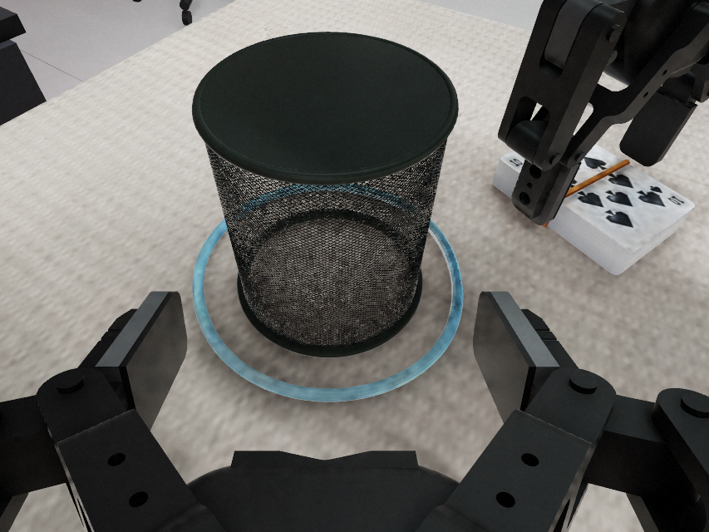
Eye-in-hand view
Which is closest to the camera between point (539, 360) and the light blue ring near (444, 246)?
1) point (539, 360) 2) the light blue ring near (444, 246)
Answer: 1
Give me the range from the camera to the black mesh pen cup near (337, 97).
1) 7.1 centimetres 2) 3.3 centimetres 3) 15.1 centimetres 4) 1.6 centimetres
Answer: 3
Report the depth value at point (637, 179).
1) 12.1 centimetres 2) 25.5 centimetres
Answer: 2
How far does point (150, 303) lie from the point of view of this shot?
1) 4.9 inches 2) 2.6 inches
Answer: 1
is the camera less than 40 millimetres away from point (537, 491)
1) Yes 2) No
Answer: 2
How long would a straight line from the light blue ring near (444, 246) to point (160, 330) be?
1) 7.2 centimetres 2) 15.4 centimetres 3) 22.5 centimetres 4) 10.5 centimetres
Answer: 2
